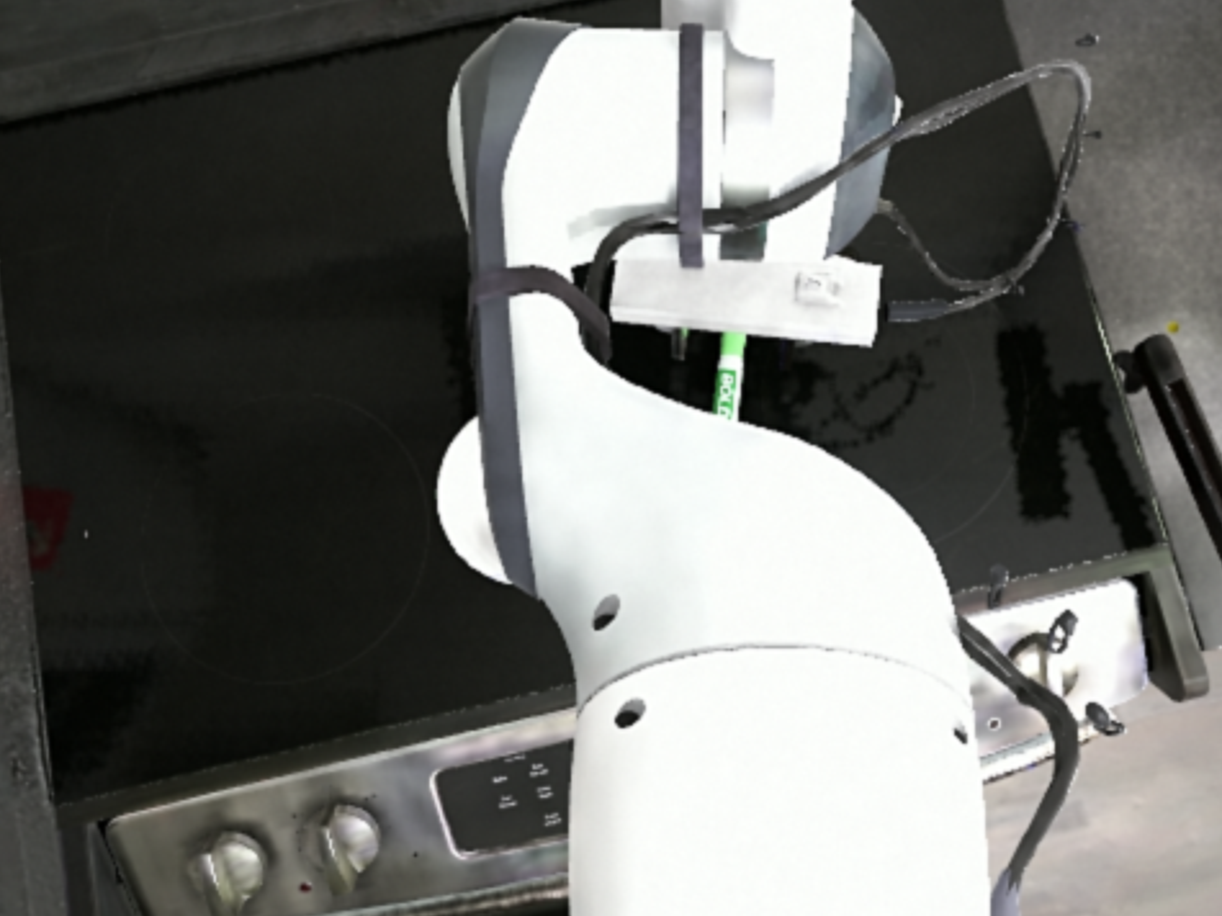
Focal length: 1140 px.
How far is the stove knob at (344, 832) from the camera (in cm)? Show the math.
Real span ≈ 5.2 cm
Edge pixels: (319, 871), (361, 808)
Apparent span = √((361 - 319)² + (871 - 808)²) = 76 px
Distance = focal length × real span / apparent span = 1140 × 5.2 / 76 = 78.0 cm
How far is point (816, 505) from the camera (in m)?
0.309
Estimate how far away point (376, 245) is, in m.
0.862
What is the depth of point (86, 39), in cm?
88.2
